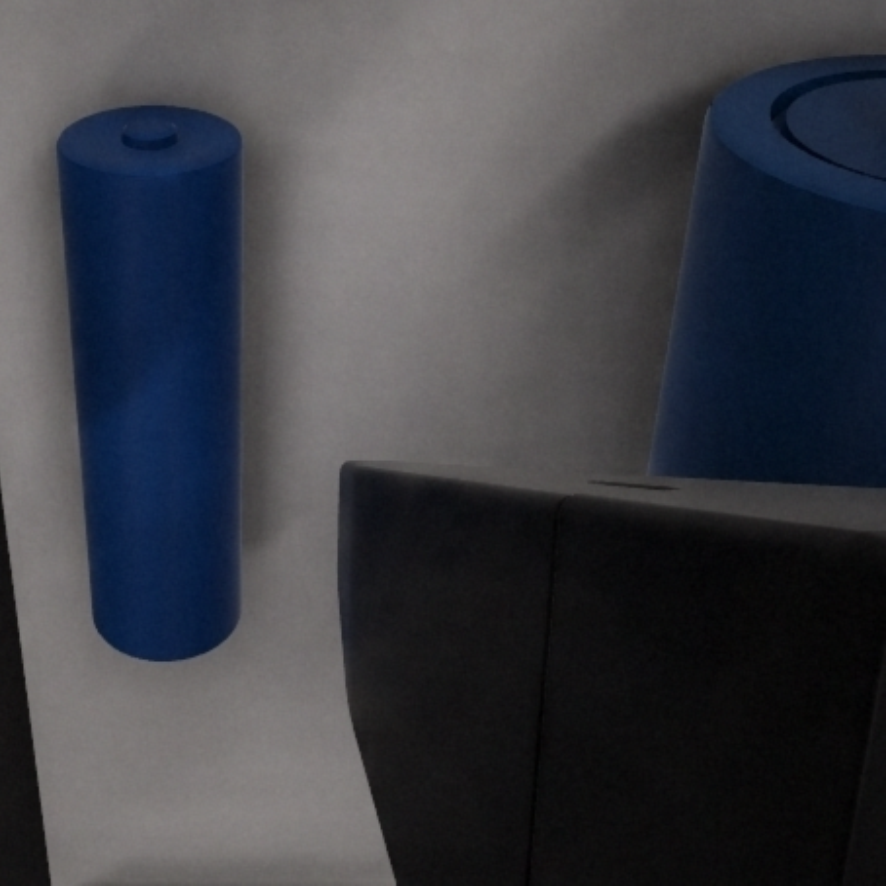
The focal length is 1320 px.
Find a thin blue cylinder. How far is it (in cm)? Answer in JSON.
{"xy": [139, 182], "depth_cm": 9.8}
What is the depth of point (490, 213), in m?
0.116
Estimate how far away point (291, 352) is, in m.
0.123
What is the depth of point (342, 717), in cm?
15.0
